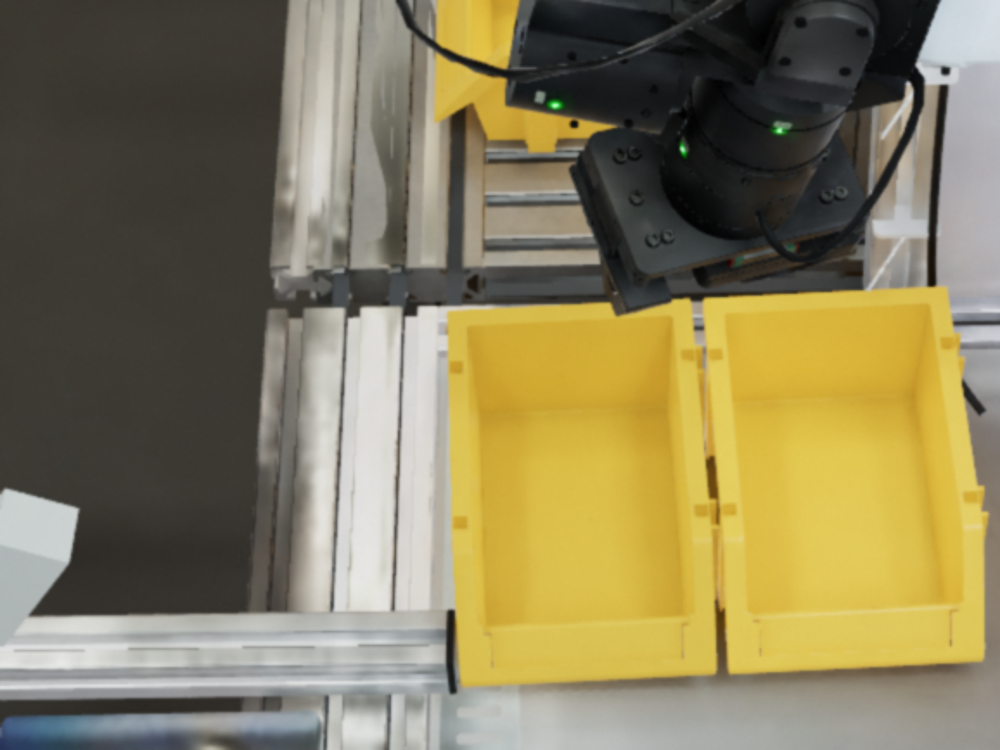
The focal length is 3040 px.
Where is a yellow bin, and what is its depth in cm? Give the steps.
Pixel: (594, 536)
Edges: (573, 304), (592, 680)
Apparent size = sqrt((592 - 573)^2 + (680 - 304)^2) = 376 px
Actual size: about 18.7 cm
Depth = focal length * actual size / apparent size = 3040 * 18.7 / 376 = 151.2 cm
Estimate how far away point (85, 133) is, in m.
2.657
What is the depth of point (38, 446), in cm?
246.3
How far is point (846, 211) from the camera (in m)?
1.209
